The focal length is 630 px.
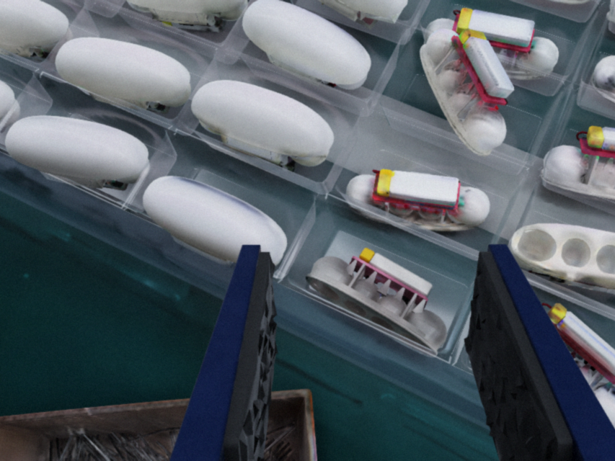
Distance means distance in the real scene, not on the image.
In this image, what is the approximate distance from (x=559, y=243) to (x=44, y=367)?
8.77 inches

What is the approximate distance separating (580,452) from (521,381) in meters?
0.016

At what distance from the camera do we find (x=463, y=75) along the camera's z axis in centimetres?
24.4

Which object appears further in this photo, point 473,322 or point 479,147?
point 479,147

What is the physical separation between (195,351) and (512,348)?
0.633 feet

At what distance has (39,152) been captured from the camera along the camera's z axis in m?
0.260

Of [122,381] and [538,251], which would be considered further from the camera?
[122,381]

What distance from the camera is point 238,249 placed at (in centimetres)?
23.8

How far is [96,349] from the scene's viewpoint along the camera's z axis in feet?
0.922

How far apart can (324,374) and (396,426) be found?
0.118ft

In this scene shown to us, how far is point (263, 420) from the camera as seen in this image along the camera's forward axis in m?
0.110

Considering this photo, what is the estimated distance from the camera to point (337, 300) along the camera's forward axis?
0.833 ft

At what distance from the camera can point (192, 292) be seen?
0.282 meters

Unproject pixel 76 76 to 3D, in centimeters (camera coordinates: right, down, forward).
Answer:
(-10.0, -6.7, 27.6)

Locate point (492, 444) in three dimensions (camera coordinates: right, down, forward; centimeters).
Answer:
(7.2, 8.3, 24.3)

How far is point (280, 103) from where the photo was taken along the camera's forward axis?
249 millimetres

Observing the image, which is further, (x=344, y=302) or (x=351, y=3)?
(x=351, y=3)
